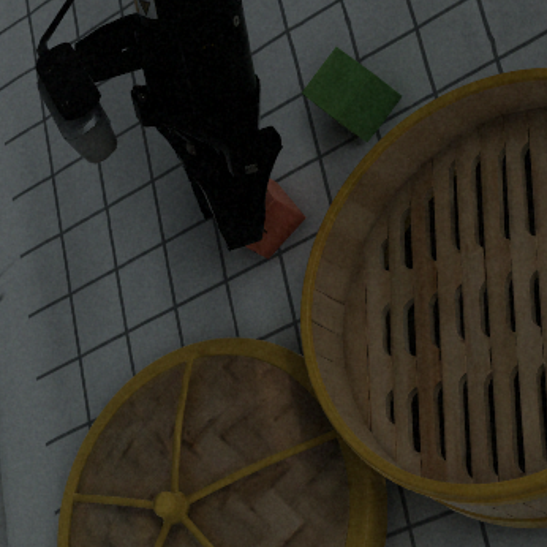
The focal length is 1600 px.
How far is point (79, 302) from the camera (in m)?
1.052
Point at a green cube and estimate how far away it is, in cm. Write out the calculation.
Location: (358, 84)
Edges: (318, 69), (385, 120)
Span in pixels = √((385 - 318)² + (120 - 69)²) = 84 px
Physical span ≈ 4.9 cm
Distance = focal length × physical span / span in pixels = 1600 × 4.9 / 84 = 93.3 cm
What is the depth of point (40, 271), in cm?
108.5
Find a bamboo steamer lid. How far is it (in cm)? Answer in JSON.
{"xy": [201, 492], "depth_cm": 89.2}
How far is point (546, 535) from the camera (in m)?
0.794
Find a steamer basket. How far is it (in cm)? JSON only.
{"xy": [345, 359], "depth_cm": 86.6}
